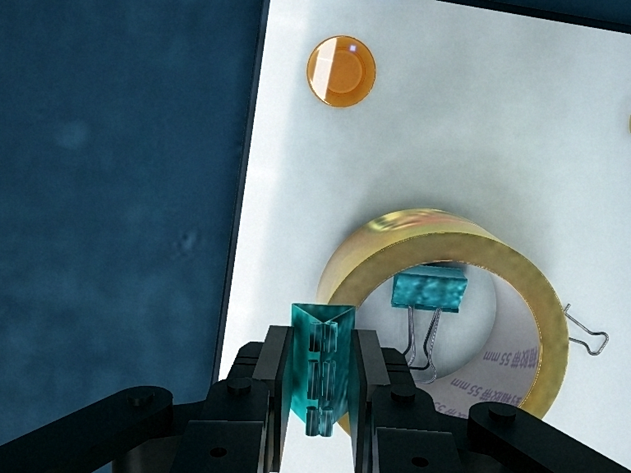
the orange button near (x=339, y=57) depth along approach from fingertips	10.9 cm
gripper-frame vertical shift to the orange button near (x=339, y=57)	up 9.4 cm
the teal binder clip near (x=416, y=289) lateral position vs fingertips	right 4.3 cm
